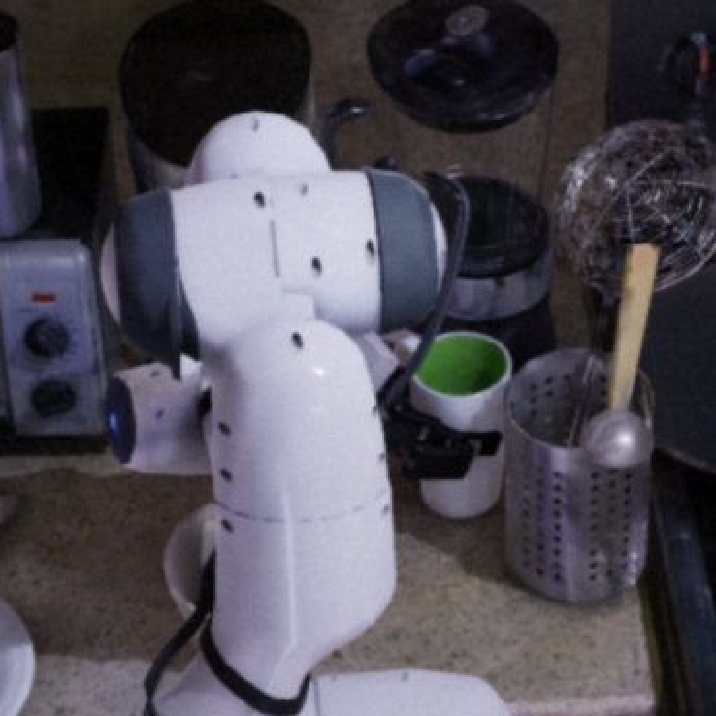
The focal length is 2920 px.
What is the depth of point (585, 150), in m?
2.42
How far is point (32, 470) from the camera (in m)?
2.56
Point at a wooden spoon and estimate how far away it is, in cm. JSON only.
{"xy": [643, 259], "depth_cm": 231.3}
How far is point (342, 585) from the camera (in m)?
1.80
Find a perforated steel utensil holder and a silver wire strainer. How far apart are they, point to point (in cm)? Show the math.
Perforated steel utensil holder: pixel (575, 586), depth ≈ 239.9 cm
Silver wire strainer: pixel (557, 202), depth ≈ 240.2 cm
Gap in the image plane ≈ 31.6 cm
Depth gap = 240.2 - 239.9 = 0.3 cm
Distance = √(gap in the image plane² + depth gap²) = √(31.6² + 0.3²) = 31.6 cm
